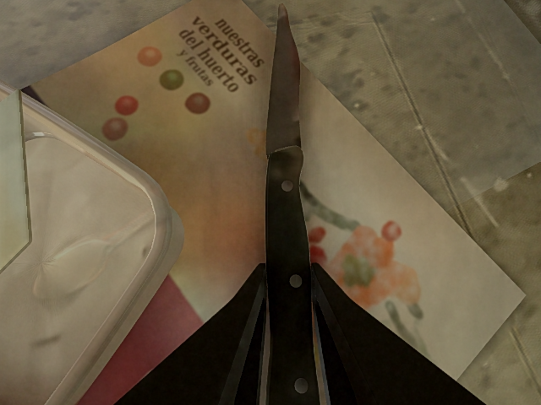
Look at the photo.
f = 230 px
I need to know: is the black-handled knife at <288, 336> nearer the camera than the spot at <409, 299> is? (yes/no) yes
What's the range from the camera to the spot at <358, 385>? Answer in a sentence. In camera coordinates, the spot at <358, 385> has a depth of 4.6 cm.
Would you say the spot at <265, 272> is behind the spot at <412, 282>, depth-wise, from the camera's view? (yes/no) no
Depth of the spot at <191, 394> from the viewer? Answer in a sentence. The spot at <191, 394> lies at roughly 4.0 cm from the camera.
